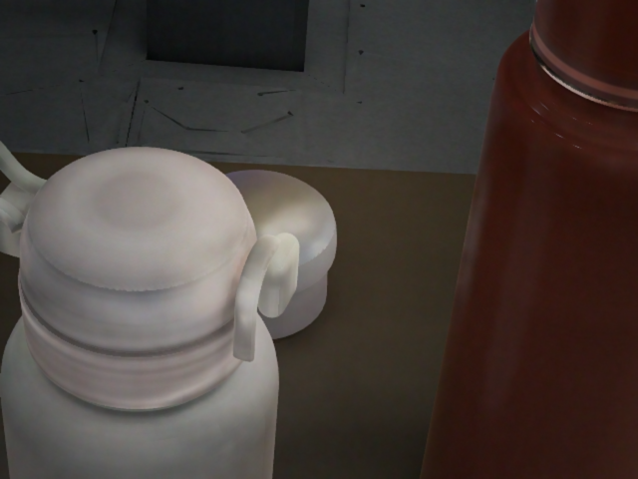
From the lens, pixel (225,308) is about 40.5 centimeters away.
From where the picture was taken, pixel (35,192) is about 42.7 centimeters away.
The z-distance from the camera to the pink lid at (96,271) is 39.1 centimeters.
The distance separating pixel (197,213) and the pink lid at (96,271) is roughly 3.3 centimeters.
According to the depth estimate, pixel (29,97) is 112.2 centimeters from the camera.
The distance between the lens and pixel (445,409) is 55.2 centimeters.
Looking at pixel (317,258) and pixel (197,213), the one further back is pixel (317,258).
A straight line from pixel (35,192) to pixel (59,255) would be 3.9 centimeters long.
